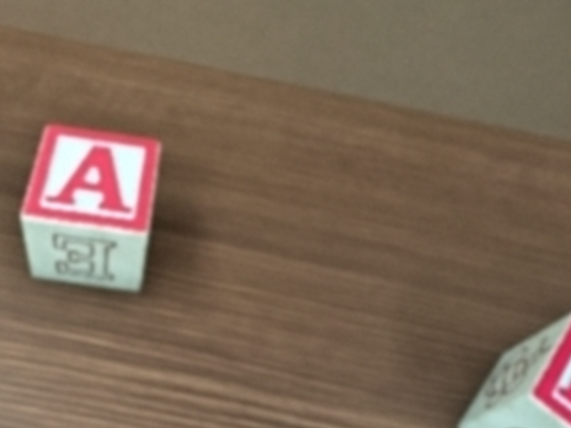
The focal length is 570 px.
viewer distance to the spot at pixel (488, 160)	22.4 cm
larger camera distance the spot at pixel (95, 373) or the spot at pixel (196, 269)	The spot at pixel (196, 269)
the spot at pixel (164, 357) distance from viewpoint	14.4 cm
the spot at pixel (180, 22) distance from lens	19.8 cm
direct distance the spot at pixel (164, 357)–the spot at pixel (488, 160)	14.0 cm
the spot at pixel (554, 201) depth	22.1 cm
